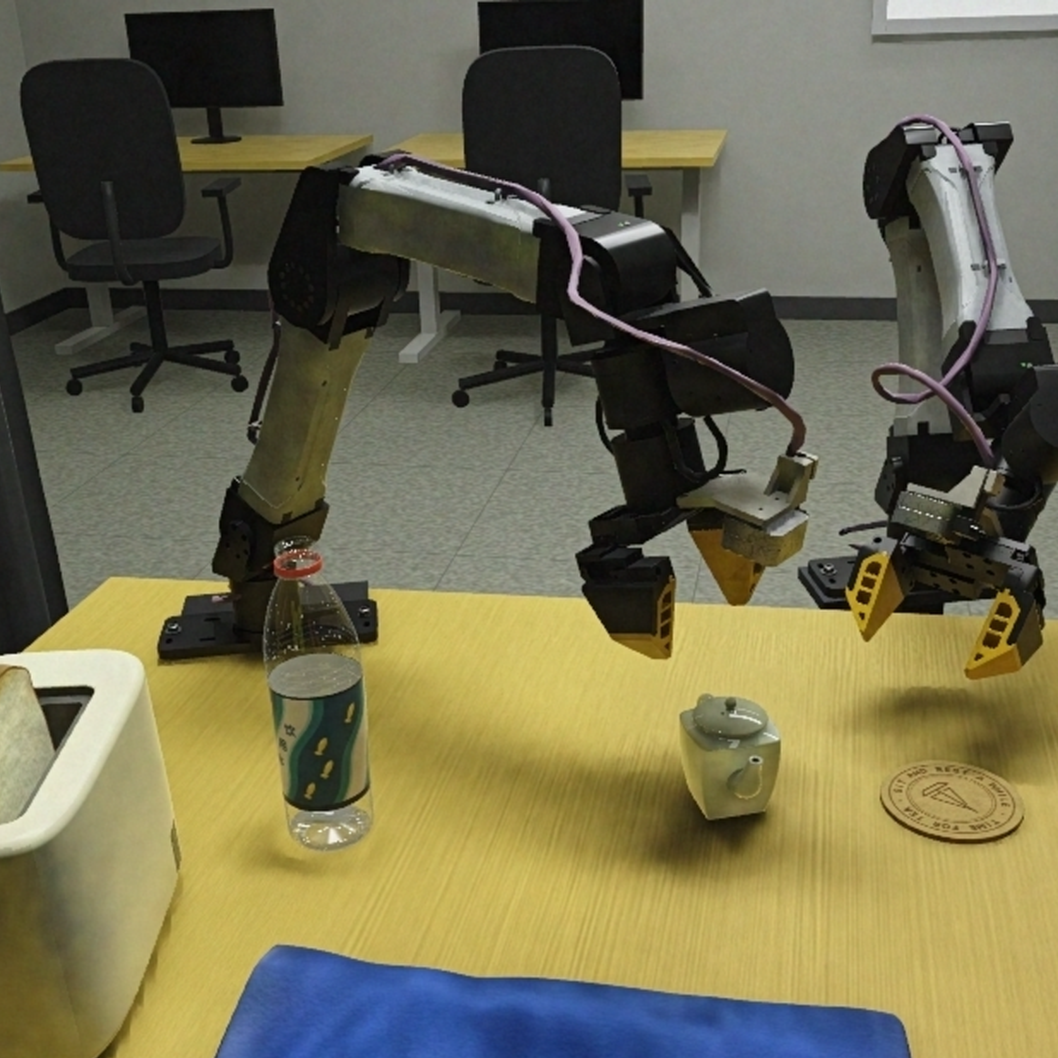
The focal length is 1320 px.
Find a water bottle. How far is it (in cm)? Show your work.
Location: (336, 769)
Endpoints: (296, 536), (338, 850)
Span in pixels = √((338 − 296)² + (850 − 536)²) = 317 px
Real span ≈ 22.1 cm
Distance = focal length × real span ÷ span in pixels = 1320 × 22.1 ÷ 317 = 92.0 cm
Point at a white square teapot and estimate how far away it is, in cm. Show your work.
Location: (735, 781)
Endpoints: (683, 764), (778, 764)
Span in pixels = 778 − 683 = 95 px
Real span ≈ 6.7 cm
Distance = focal length × real span ÷ span in pixels = 1320 × 6.7 ÷ 95 = 93.1 cm
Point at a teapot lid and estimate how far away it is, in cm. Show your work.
Location: (733, 709)
Endpoints: (691, 717), (768, 717)
Span in pixels = 768 − 691 = 77 px
Real span ≈ 5.3 cm
Distance = focal length × real span ÷ span in pixels = 1320 × 5.3 ÷ 77 = 90.9 cm
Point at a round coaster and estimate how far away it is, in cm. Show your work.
Location: (956, 798)
Endpoints: (882, 802), (1023, 802)
Span in pixels = 1023 − 882 = 141 px
Real span ≈ 9.7 cm
Distance = focal length × real span ÷ span in pixels = 1320 × 9.7 ÷ 141 = 90.8 cm
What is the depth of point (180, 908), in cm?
87.3
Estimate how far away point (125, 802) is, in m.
0.779
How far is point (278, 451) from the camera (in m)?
1.091
